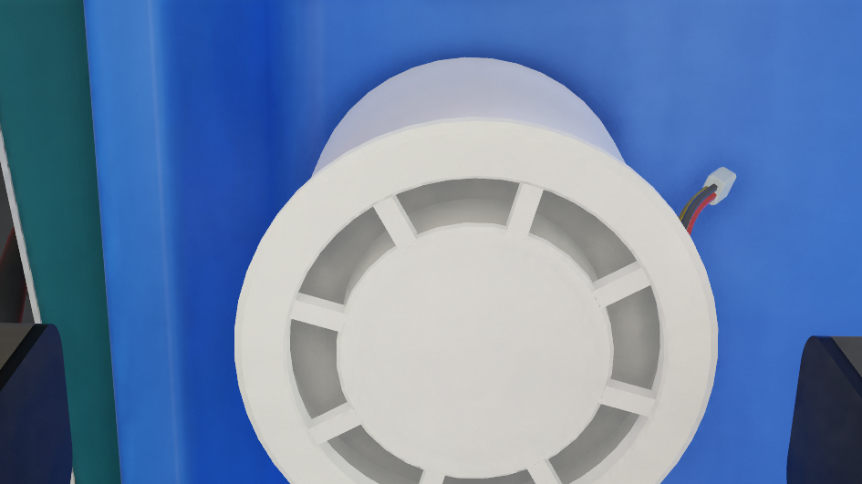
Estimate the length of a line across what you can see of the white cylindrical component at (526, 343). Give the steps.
Actual span ≈ 5.6 cm
Endpoints: (277, 214), (696, 431)
Apparent span = √((696 − 277)² + (431 − 214)²) = 472 px
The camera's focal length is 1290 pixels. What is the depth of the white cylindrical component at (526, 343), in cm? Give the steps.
Depth = focal length × actual span / apparent span = 1290 × 5.6 / 472 = 15.3 cm
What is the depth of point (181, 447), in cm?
19.1
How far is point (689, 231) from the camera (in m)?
0.183
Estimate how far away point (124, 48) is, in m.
0.167
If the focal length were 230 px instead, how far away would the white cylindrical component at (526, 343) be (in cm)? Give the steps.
Depth = focal length × actual span / apparent span = 230 × 5.6 / 472 = 2.7 cm
